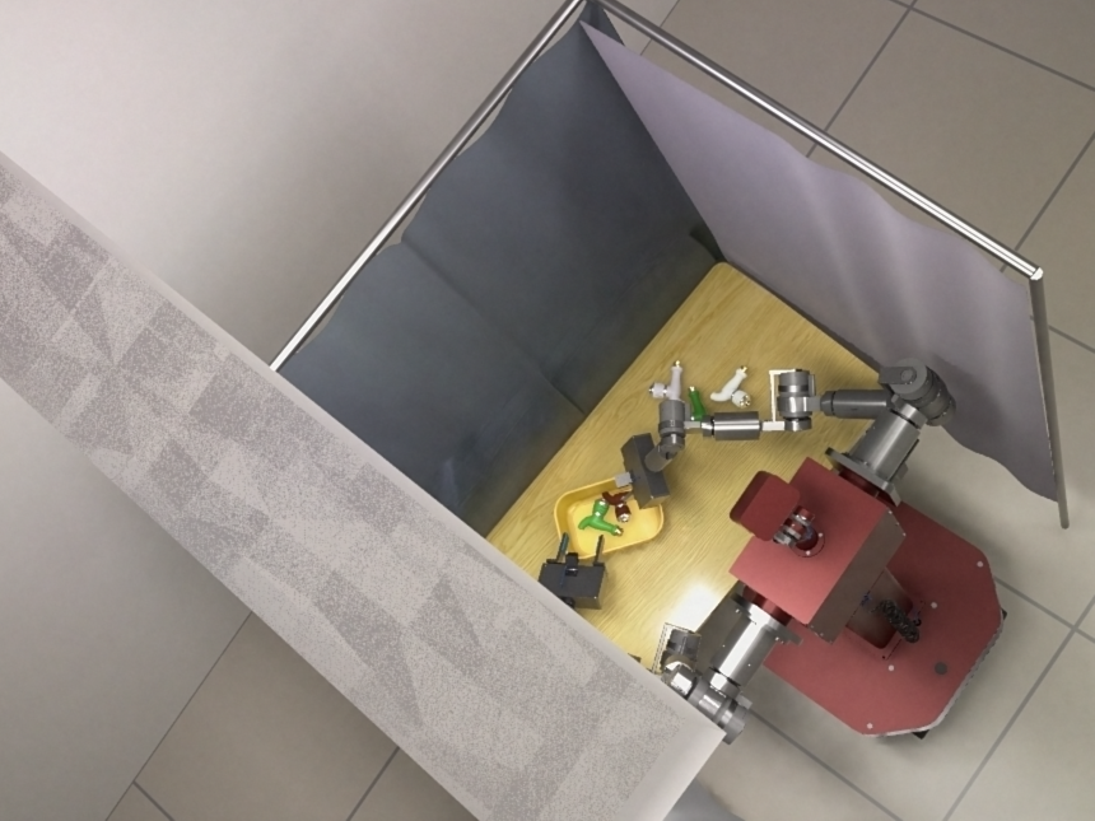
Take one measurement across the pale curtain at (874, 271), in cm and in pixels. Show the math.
Actual span ~ 100.1 cm
Opposite edges: (601, 56), (1044, 405)
Span in the image = sqrt((1044 - 601)**2 + (405 - 56)**2) = 564 px
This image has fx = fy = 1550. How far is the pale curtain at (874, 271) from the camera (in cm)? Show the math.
Depth = focal length * actual span / span in the image = 1550 * 100.1 / 564 = 275.1 cm
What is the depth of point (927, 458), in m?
4.028
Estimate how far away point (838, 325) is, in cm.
343.3
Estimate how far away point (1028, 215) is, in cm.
411.9
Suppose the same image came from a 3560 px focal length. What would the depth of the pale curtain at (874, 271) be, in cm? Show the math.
Depth = focal length * actual span / span in the image = 3560 * 100.1 / 564 = 631.8 cm
